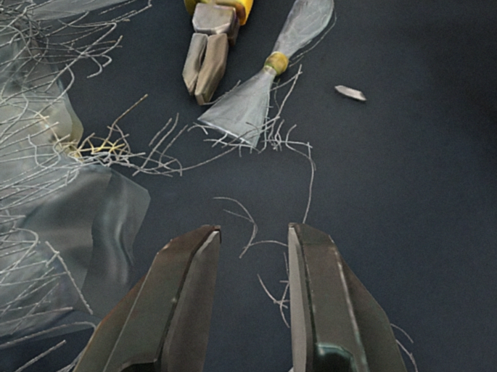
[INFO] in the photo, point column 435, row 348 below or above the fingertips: Below.
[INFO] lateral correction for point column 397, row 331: 2 inches right.
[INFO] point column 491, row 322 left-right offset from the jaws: 4 inches right.
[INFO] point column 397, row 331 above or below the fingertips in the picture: Below.
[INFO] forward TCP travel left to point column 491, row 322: 1 inch.
